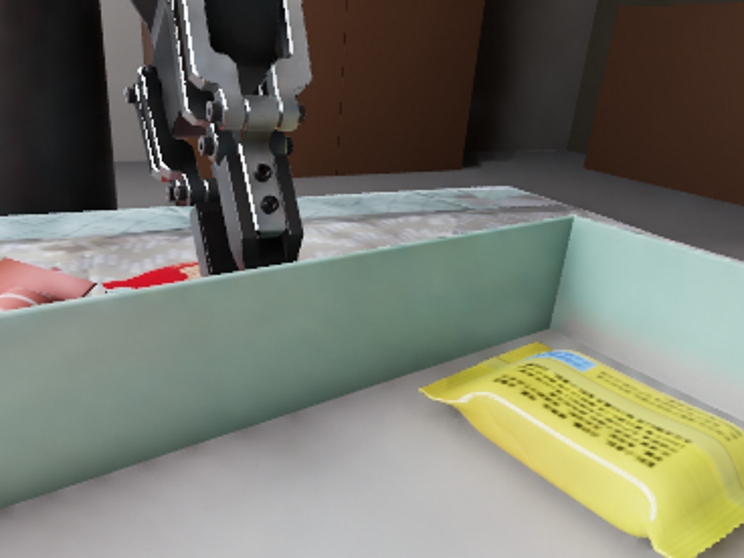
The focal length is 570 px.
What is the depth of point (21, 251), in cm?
31.0
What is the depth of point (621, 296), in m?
0.217
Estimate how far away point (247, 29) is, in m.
0.172
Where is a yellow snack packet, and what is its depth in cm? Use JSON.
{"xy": [654, 455], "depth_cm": 13.9}
